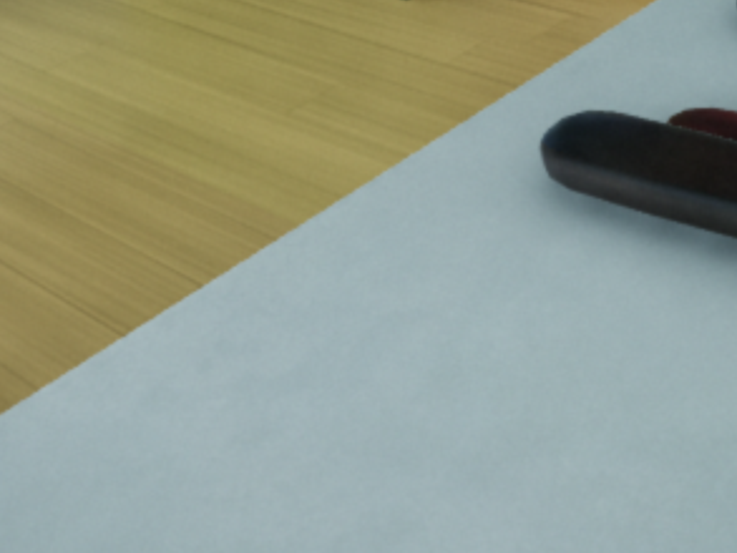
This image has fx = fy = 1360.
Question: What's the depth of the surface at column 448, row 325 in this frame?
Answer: About 35.0 centimeters.

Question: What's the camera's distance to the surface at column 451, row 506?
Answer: About 29.7 centimeters.

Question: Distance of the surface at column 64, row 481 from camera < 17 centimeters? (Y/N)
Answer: N.

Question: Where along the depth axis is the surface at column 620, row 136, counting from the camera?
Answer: About 37.4 centimeters.

